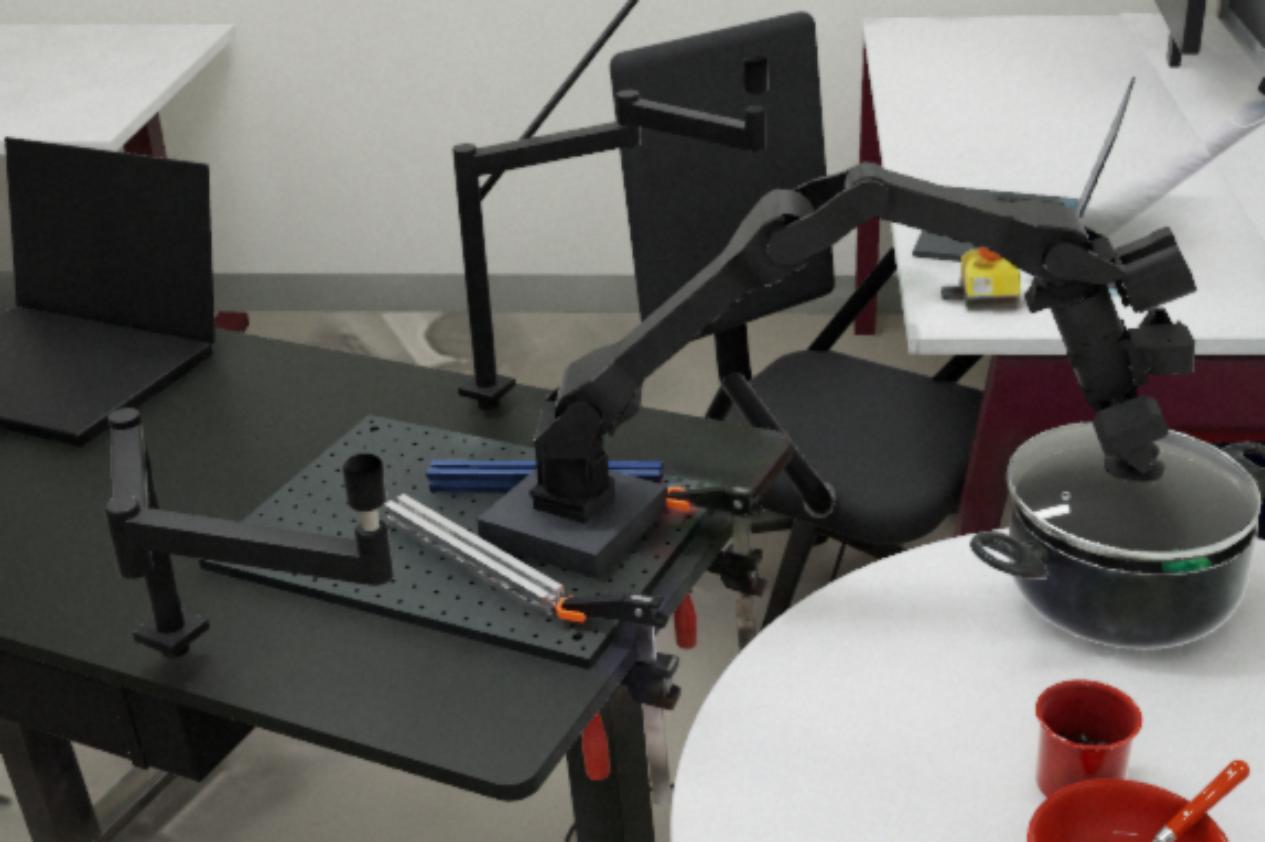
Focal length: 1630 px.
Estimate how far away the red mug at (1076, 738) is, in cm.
139.2
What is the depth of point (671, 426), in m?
1.86
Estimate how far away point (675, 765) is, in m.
2.58
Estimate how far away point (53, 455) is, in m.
1.89
